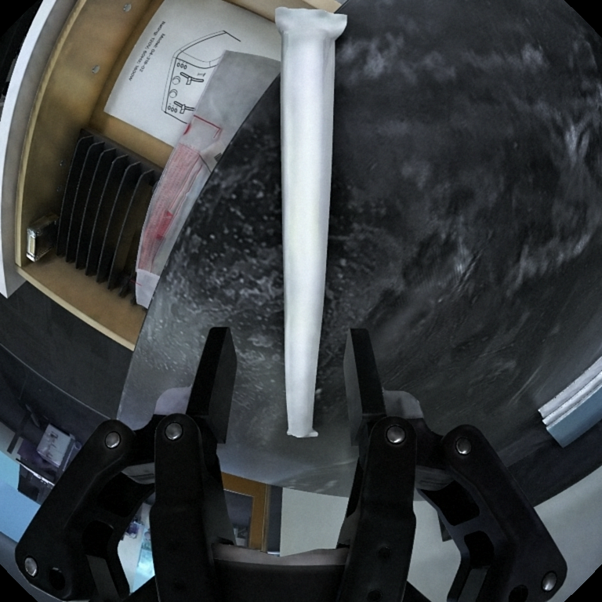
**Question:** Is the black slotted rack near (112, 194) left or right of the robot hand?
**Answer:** left

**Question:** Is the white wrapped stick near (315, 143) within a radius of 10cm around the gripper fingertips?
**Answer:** Yes

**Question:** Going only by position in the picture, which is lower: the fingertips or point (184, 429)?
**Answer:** Point (184, 429)

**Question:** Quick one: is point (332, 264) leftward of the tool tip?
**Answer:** No

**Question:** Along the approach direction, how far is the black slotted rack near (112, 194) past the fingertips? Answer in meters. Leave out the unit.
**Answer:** 0.162

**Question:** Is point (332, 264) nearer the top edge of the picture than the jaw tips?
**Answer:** Yes

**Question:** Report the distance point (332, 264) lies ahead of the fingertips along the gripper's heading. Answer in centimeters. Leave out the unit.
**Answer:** 2.5

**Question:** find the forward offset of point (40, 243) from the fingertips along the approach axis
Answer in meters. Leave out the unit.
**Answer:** 0.121

